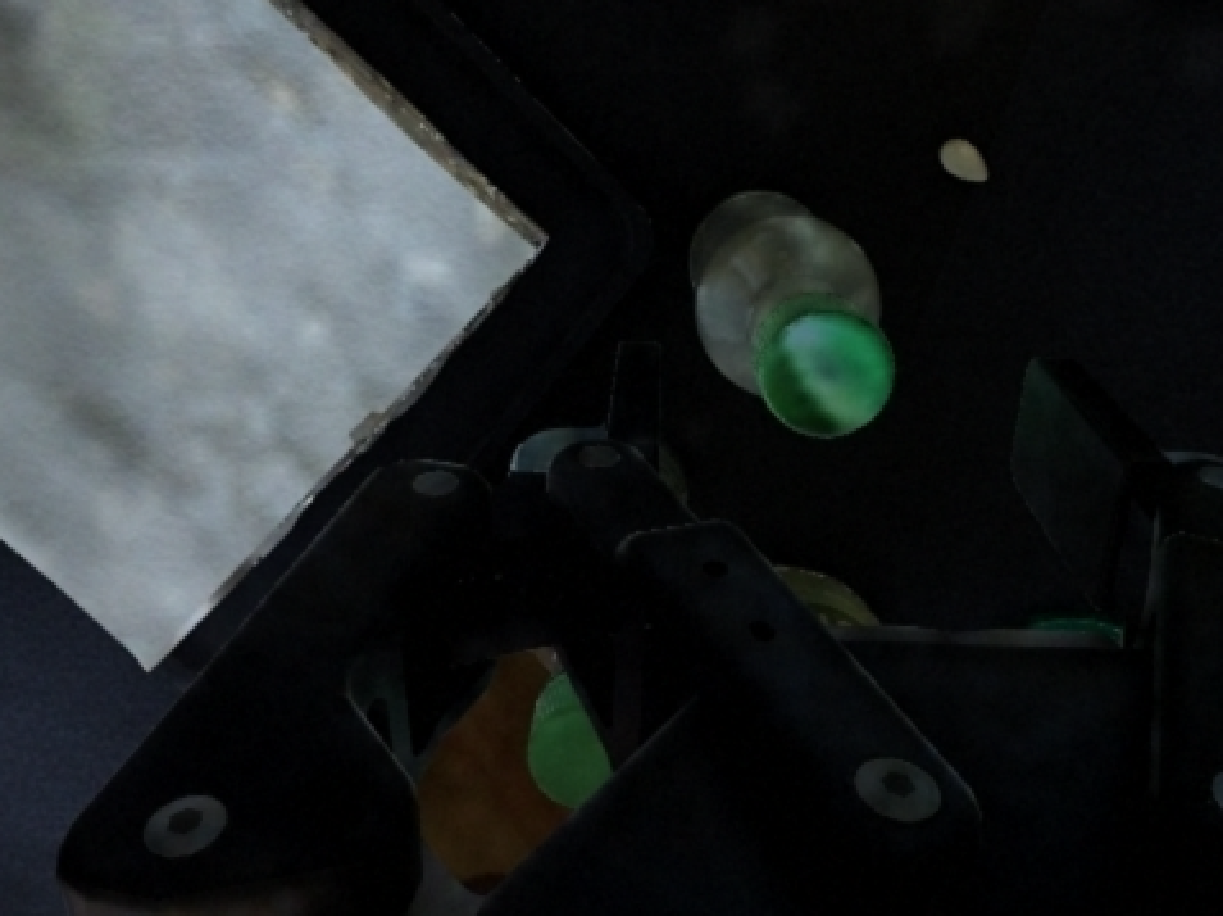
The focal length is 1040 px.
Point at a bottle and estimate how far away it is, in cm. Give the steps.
Position in the image: (737, 265)
Edges: (697, 323), (845, 236)
Size in pixels = √((845 − 697)² + (323 − 236)²) = 172 px
Actual size ≈ 4.2 cm
Depth = focal length × actual size / size in pixels = 1040 × 4.2 / 172 = 25.4 cm
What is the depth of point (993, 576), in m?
0.39
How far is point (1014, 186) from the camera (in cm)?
35.4
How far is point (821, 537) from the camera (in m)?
0.38
